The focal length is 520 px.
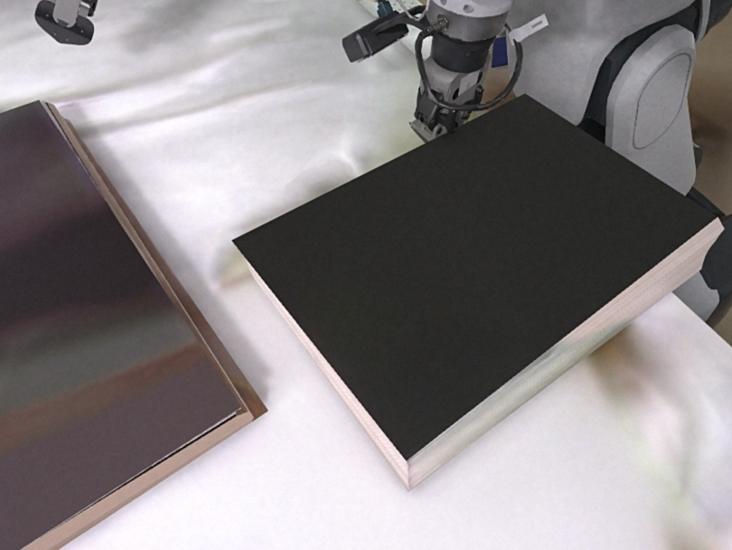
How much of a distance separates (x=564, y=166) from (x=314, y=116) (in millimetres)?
335

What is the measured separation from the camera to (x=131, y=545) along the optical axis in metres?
0.387

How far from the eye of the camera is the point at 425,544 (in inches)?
14.79

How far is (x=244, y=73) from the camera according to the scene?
2.521 feet

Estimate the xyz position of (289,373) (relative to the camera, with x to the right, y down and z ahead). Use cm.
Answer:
(-6.7, 8.8, 46.8)

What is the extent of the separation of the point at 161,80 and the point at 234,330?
449 millimetres

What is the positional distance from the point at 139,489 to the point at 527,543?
29.1 centimetres

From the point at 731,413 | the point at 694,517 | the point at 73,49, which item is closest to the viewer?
the point at 694,517

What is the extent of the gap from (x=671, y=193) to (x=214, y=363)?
460 mm

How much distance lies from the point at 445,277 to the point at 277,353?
0.168 m

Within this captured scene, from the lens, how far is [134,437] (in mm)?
397

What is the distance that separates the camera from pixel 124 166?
2.132 feet

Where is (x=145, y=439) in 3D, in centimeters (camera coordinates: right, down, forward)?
(-16.3, 12.2, 39.6)

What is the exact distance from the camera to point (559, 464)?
40.6 centimetres

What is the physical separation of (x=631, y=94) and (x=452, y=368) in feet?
1.649

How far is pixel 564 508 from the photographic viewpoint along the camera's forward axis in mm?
385

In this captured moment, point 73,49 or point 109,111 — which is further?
point 73,49

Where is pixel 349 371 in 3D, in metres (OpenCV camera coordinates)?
(-0.012, 0.073, 0.395)

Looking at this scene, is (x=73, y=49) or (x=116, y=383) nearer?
(x=116, y=383)

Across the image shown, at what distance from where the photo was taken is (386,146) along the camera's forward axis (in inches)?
25.94

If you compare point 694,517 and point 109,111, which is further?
point 109,111

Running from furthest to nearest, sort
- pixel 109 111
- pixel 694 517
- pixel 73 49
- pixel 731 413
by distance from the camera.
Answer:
pixel 73 49 > pixel 109 111 > pixel 731 413 > pixel 694 517

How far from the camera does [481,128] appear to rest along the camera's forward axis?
1.881 ft
